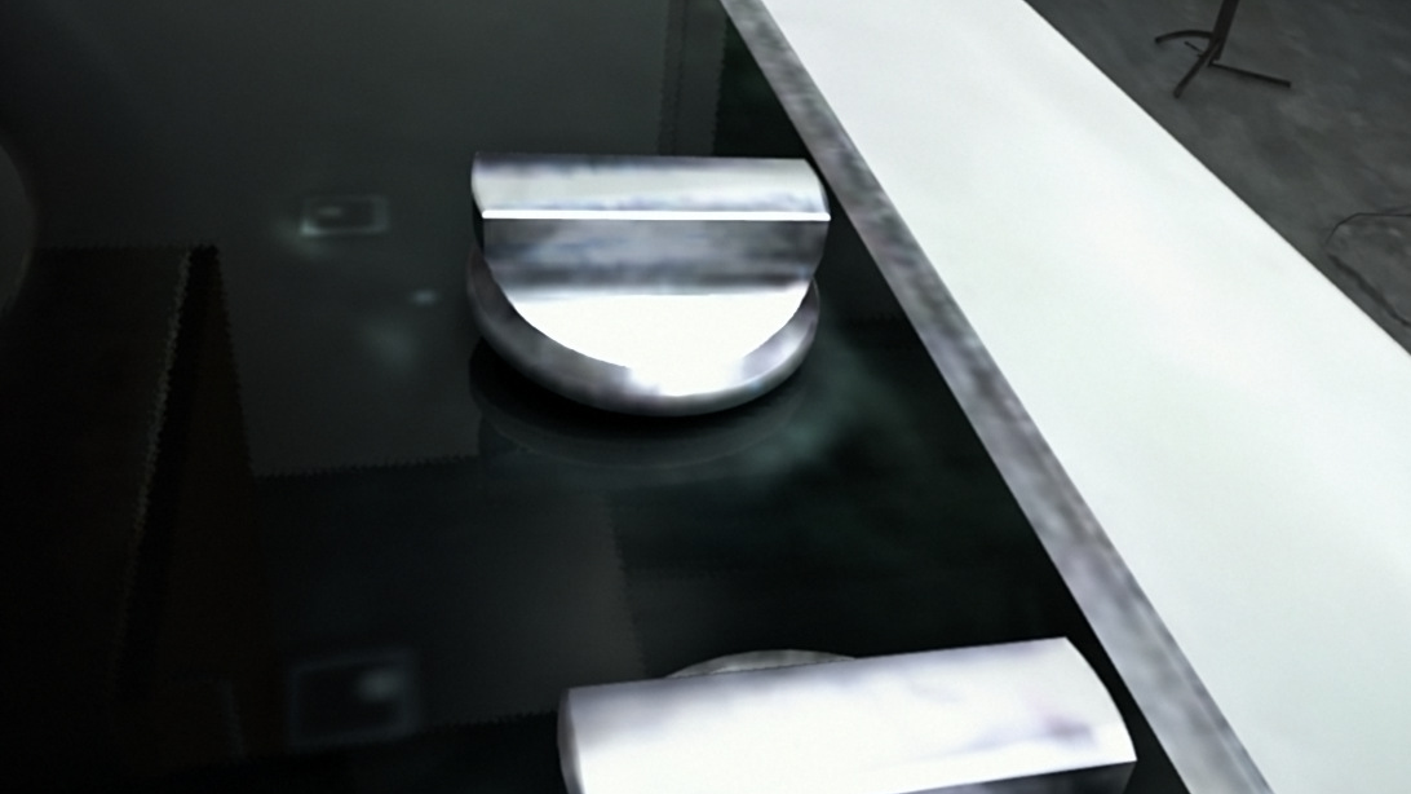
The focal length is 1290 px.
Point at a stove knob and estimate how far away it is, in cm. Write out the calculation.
Pixel: (690, 290)
Endpoints: (466, 281), (817, 289)
Size in pixels = √((817 - 466)² + (289 - 281)²) = 351 px
Physical size ≈ 4.0 cm
Distance = focal length × physical size / size in pixels = 1290 × 4.0 / 351 = 14.7 cm
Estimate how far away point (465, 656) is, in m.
0.112
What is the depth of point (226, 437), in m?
0.131
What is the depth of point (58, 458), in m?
0.126
